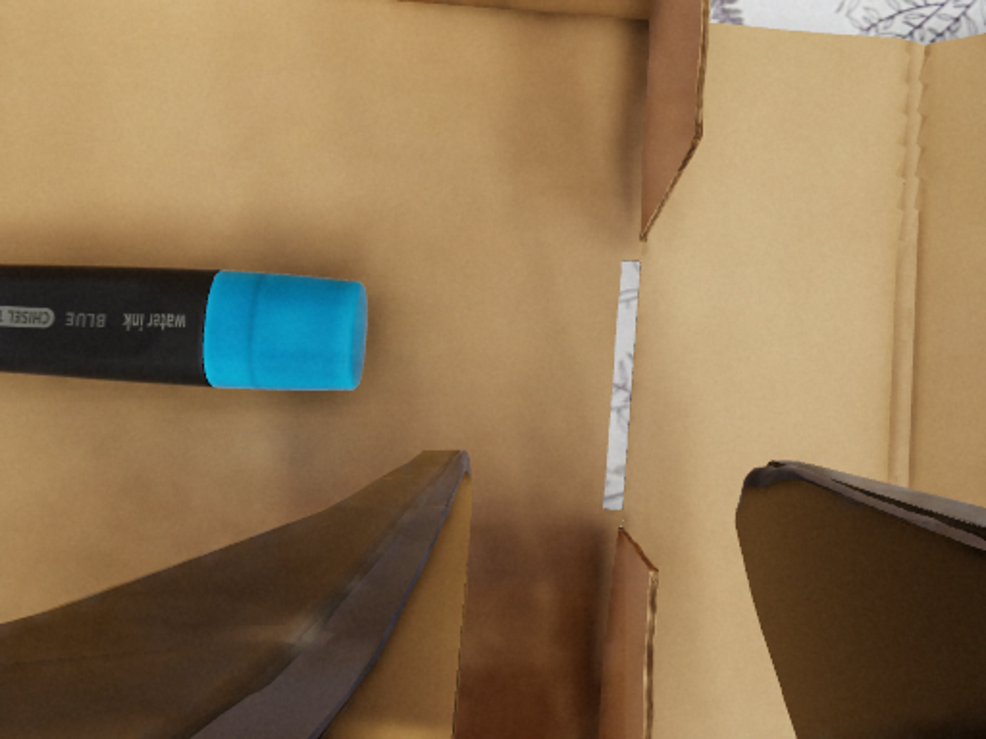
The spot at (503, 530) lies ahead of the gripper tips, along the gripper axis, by 0.05 metres.
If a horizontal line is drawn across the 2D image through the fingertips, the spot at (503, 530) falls below it.
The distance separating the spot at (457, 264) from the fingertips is 0.11 metres.
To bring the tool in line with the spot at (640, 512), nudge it right.
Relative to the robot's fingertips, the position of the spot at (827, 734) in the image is lower.
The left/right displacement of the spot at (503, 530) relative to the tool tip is 0.01 metres to the left.
